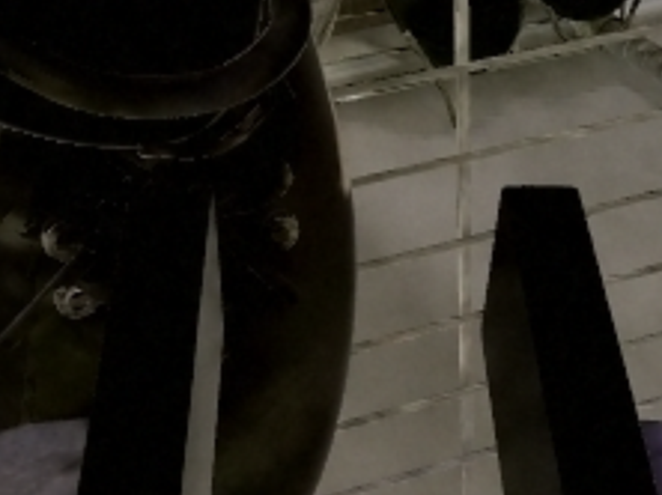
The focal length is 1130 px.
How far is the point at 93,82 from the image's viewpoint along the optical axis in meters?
0.172

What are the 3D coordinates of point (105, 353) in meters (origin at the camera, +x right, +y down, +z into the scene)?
(-0.018, 0.008, 0.090)

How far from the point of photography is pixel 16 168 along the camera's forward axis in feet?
0.646

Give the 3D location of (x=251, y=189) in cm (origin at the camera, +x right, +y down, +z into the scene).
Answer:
(-1.5, -1.1, 21.5)

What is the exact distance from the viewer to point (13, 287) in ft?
0.732

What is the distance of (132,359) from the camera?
9.0cm

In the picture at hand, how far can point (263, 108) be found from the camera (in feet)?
0.619

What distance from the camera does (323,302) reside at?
267 millimetres

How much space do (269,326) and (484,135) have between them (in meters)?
0.577

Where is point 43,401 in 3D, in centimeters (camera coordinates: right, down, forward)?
(-6.1, 3.2, 24.1)

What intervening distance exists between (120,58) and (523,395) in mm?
175

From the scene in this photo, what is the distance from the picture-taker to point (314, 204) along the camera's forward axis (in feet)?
0.822

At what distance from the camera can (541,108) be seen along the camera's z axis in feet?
2.719

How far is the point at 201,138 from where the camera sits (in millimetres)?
198
